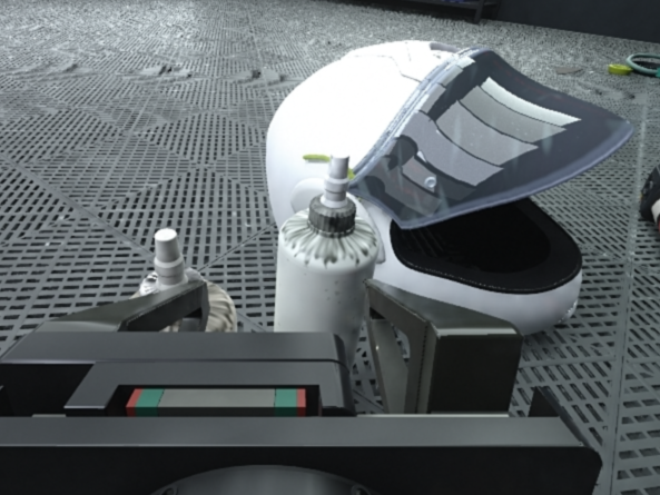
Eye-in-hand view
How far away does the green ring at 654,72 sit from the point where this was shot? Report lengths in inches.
60 in
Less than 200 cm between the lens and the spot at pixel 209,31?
yes
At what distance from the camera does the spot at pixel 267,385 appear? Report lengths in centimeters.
7 cm
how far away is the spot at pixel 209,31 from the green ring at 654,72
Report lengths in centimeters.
172 cm
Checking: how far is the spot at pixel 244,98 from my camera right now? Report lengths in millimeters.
972 mm
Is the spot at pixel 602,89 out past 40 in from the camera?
yes
